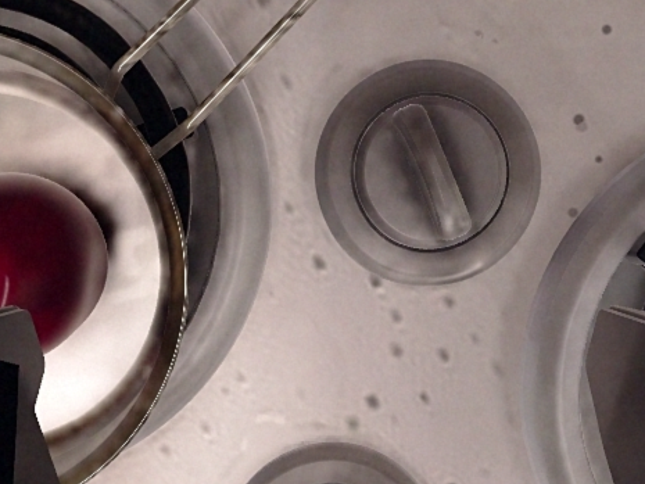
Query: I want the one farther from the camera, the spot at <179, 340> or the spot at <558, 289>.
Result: the spot at <558, 289>
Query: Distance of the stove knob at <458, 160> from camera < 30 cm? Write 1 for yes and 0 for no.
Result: 1
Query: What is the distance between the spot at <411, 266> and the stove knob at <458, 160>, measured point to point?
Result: about 2.7 cm
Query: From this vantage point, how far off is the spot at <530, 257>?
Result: about 24.3 cm
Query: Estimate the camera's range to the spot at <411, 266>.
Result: about 23.8 cm
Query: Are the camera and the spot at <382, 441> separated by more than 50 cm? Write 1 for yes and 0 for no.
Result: 0
